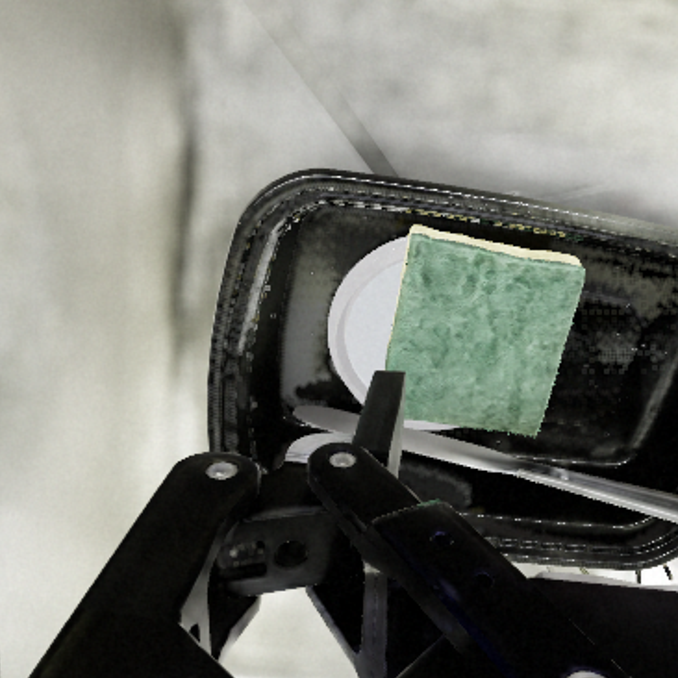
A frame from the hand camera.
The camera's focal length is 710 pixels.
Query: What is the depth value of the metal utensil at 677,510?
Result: 0.277m
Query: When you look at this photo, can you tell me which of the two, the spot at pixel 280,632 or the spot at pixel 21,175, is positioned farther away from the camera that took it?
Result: the spot at pixel 280,632
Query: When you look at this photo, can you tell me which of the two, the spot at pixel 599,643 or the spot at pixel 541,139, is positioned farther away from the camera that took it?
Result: the spot at pixel 541,139
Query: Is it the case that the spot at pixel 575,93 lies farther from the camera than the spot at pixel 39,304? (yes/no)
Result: yes
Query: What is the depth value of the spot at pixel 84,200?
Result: 0.232m
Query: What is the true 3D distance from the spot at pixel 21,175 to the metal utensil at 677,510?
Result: 0.261m
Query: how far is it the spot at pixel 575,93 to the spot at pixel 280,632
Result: 0.308m
